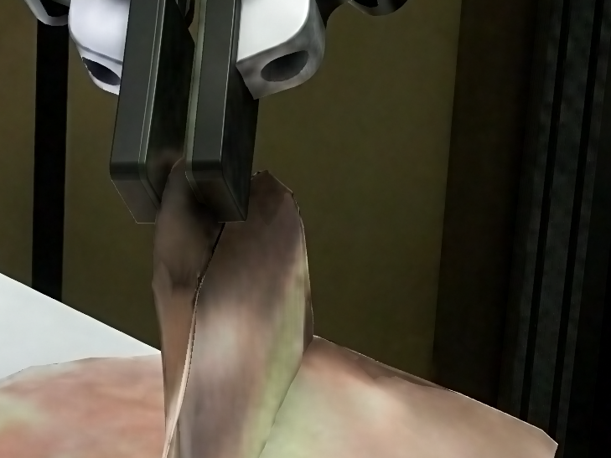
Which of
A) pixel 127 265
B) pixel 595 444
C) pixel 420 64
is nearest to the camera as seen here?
pixel 420 64

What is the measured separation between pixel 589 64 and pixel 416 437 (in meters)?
1.003

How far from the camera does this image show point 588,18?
161.7 cm

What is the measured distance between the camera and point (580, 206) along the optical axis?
1.666m

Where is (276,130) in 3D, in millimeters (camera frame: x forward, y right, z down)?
(1689, -16, -54)

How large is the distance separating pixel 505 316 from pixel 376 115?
134mm

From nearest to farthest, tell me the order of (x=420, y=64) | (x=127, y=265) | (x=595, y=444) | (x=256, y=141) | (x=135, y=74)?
(x=135, y=74)
(x=420, y=64)
(x=256, y=141)
(x=127, y=265)
(x=595, y=444)

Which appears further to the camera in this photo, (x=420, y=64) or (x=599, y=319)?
(x=599, y=319)

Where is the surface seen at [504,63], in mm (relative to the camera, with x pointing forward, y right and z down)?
(1599, 103, -85)

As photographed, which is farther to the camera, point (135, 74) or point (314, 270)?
point (314, 270)

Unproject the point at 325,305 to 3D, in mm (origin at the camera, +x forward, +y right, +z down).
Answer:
(1693, 11, 42)

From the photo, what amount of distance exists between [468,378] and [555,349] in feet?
0.188

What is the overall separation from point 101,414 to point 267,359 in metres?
0.100

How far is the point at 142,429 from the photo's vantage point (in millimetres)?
689

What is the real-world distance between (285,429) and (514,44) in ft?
3.250

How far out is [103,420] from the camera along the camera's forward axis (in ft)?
2.277

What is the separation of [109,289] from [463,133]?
12.72 inches

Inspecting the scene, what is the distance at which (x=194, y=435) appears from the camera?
1.818 ft

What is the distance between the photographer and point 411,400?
2.187 feet

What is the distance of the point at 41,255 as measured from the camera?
1.278 metres

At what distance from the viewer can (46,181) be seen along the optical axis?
4.148 ft

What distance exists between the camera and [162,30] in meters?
0.546

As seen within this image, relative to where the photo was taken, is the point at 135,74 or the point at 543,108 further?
the point at 543,108
